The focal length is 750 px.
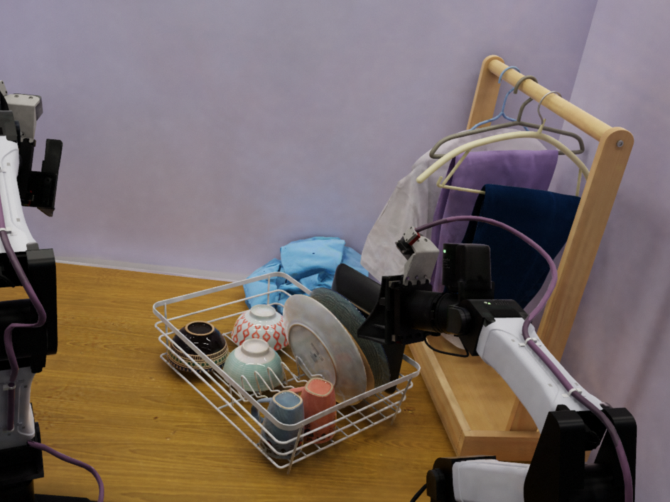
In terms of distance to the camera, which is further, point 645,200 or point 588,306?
point 588,306

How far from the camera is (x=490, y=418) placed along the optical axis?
1.369 m

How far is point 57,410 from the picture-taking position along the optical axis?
1221 mm

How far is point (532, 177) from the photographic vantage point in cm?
144.9

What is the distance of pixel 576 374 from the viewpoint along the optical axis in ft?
4.714

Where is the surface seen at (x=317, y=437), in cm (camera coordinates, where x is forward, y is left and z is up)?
(119.3, 2.8, -29.7)

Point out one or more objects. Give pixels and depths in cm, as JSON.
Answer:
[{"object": "white wire dish rack", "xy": [267, 413], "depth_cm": 110.7}, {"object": "cream hanger", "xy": [502, 137], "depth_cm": 124.2}]

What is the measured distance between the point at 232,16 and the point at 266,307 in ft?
1.931

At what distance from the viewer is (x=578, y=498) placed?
751mm

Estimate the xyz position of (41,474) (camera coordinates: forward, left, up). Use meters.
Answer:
(0.969, 0.384, -0.293)

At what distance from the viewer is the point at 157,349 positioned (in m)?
1.421

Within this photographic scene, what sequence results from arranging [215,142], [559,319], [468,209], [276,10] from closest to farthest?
[559,319], [468,209], [276,10], [215,142]

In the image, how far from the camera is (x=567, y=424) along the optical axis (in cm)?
74.4

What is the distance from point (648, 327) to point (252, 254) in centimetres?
87.9

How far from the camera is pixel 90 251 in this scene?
1.707m

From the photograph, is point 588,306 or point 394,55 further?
point 394,55

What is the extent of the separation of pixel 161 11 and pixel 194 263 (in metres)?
0.564

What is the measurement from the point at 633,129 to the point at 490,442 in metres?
0.596
